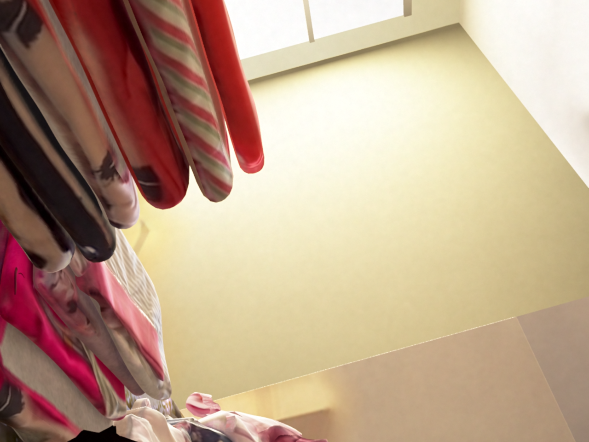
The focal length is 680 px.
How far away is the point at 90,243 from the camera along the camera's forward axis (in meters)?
0.39

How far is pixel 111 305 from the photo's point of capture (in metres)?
0.50

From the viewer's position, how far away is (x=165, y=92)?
33.7 cm

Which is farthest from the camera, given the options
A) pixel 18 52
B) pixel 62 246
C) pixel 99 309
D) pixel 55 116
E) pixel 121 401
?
pixel 121 401

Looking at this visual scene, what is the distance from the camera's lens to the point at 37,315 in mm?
460

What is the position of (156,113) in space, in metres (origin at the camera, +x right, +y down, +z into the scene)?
(-0.071, -0.055, 0.351)

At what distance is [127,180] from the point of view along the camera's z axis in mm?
380

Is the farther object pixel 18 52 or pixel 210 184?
pixel 210 184

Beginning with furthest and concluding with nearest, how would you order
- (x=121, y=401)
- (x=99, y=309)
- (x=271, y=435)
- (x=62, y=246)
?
(x=271, y=435) → (x=121, y=401) → (x=99, y=309) → (x=62, y=246)

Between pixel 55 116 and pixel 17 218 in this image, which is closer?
pixel 55 116

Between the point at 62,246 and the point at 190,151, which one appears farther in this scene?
the point at 62,246

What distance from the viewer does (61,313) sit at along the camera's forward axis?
0.49 m

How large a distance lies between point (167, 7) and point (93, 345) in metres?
0.31

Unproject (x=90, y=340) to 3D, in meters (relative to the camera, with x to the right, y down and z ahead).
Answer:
(-0.155, 0.091, 0.522)

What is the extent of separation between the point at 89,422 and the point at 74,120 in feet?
1.01

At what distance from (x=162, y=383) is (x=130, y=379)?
0.03 metres

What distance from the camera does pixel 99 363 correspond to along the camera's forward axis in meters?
0.57

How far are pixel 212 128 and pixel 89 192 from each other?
0.08 m

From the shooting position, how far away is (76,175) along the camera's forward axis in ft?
1.21

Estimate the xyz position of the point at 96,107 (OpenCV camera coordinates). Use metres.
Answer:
(-0.101, -0.058, 0.350)

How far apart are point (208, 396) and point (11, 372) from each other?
1.750 feet

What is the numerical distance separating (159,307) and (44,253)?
0.30m

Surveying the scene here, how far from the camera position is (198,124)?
1.146 feet
